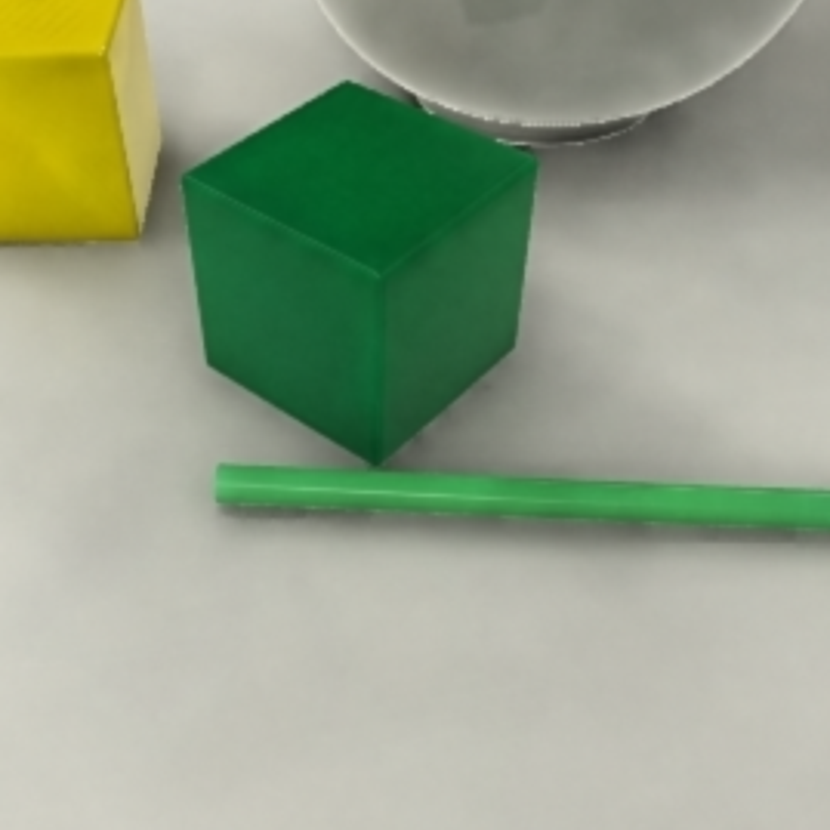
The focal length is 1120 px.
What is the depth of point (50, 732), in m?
0.186
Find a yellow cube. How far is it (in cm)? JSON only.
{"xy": [75, 121], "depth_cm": 25.6}
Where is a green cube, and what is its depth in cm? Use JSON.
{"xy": [427, 239], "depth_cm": 19.8}
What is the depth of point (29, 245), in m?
0.280
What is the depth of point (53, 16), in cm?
25.5
